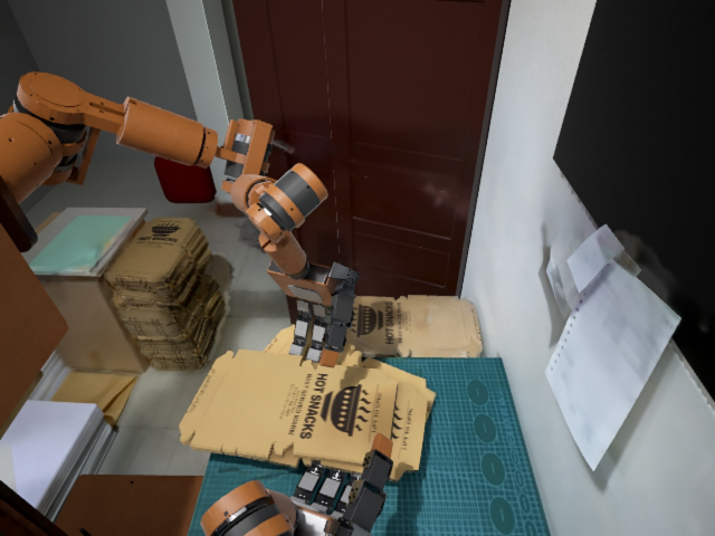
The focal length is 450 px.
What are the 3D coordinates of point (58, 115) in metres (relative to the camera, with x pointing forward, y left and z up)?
(0.672, 0.450, 0.230)

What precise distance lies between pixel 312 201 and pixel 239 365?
0.459 m

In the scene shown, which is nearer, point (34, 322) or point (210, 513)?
point (210, 513)

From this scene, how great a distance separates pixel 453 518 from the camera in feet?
2.472

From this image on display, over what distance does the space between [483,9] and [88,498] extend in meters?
1.626

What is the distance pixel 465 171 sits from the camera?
1.258 meters

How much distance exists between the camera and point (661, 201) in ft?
1.400

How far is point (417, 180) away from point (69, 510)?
53.15 inches

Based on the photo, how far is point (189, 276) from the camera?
1732 mm

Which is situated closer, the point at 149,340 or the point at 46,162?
the point at 46,162

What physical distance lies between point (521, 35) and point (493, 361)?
67.0 cm

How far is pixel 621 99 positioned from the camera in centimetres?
49.5

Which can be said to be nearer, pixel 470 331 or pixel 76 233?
pixel 470 331

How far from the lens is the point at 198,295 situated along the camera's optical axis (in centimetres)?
193.3

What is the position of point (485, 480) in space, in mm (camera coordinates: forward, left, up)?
(800, -229, -382)

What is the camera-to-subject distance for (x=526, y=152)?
2.723 ft

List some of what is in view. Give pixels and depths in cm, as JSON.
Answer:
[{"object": "flat tan cardboard box", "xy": [297, 403], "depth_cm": 85.6}]

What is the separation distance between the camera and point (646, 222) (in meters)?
0.451
